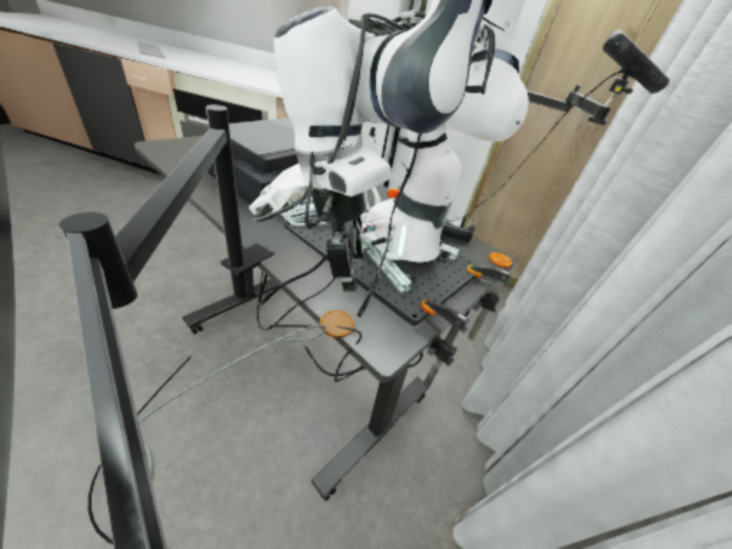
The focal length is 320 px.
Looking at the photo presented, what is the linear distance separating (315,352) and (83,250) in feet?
4.81

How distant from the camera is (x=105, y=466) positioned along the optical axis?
114 millimetres

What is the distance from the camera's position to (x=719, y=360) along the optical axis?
1.447 ft

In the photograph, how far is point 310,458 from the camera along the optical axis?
4.027ft

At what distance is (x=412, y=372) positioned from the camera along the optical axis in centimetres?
159.3

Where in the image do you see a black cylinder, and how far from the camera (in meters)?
(466, 235), 0.947 meters

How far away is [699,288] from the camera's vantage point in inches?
23.90

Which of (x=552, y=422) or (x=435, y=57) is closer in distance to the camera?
(x=435, y=57)

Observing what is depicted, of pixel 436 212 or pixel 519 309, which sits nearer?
pixel 436 212

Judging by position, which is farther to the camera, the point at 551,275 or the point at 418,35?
the point at 551,275

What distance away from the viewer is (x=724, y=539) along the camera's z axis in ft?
1.10

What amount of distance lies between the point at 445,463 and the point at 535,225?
1412 mm

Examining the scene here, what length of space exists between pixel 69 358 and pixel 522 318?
6.103 feet

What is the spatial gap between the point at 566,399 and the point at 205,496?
3.884 ft

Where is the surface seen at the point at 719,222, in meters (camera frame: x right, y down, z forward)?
(0.716, -0.106, 0.653)

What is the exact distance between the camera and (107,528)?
993mm

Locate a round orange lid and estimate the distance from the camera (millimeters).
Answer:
(340, 318), 646 millimeters

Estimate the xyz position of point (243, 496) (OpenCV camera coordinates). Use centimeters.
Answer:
(-41.8, 76.1, 110.4)

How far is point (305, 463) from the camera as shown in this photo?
1209mm
